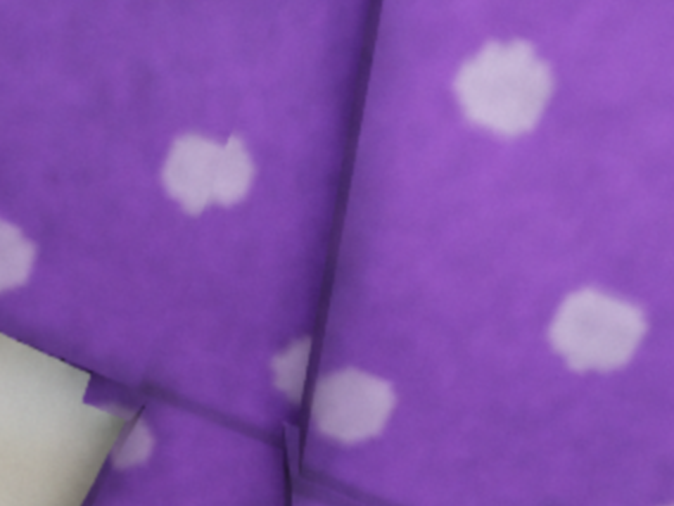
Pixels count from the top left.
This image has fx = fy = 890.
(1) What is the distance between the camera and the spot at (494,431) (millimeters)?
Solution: 94 mm.
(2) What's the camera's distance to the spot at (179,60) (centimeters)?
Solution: 8.6 cm.
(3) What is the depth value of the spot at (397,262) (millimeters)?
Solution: 87 mm.
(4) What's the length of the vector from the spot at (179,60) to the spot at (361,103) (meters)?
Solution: 0.019 m.
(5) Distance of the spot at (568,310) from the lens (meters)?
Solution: 0.088 m.
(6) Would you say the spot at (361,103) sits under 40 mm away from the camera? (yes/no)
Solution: No.
